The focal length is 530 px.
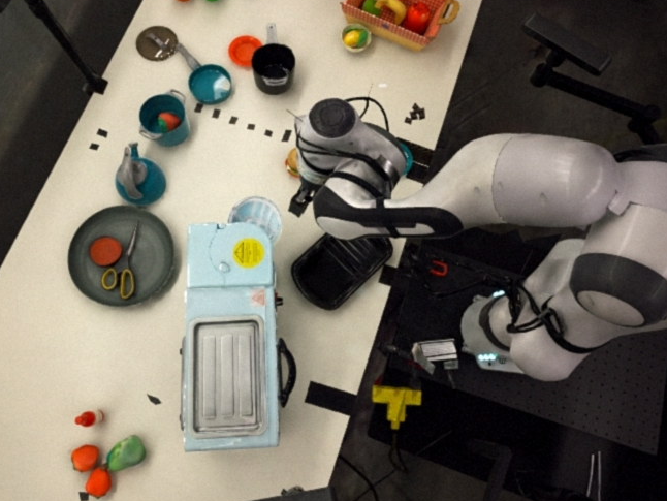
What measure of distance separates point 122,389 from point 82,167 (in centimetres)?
57.0

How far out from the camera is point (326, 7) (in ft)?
4.954

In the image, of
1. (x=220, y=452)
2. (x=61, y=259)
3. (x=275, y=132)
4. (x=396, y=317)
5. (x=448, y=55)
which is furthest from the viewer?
(x=396, y=317)

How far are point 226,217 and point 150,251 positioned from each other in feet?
0.671

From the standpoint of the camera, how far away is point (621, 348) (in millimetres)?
1305

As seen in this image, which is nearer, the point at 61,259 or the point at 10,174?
the point at 61,259

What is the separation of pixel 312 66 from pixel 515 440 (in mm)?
1077

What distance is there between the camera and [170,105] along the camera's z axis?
53.56 inches

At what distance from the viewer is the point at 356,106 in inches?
56.59

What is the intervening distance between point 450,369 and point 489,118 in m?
1.438

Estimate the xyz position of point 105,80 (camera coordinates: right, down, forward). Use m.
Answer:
(-0.610, -0.456, 1.387)

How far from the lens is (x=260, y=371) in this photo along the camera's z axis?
1.043m

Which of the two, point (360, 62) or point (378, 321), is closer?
point (378, 321)

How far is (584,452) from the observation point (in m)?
1.249

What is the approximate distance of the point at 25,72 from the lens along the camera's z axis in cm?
151.5

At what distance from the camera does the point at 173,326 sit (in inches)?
49.26

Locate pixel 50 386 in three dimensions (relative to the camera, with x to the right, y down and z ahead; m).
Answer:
(-0.649, 0.312, 1.194)
